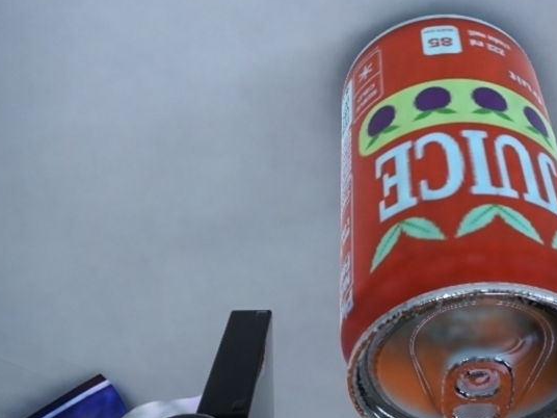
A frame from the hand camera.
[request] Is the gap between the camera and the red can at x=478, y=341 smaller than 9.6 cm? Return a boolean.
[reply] False
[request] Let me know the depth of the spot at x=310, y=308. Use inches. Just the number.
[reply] 12.5
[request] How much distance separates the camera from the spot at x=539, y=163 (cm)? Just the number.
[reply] 18.8
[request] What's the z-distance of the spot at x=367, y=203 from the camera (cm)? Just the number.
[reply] 19.1
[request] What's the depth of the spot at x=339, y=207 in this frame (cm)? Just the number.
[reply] 28.5
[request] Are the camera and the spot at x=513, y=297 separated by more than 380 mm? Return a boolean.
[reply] False
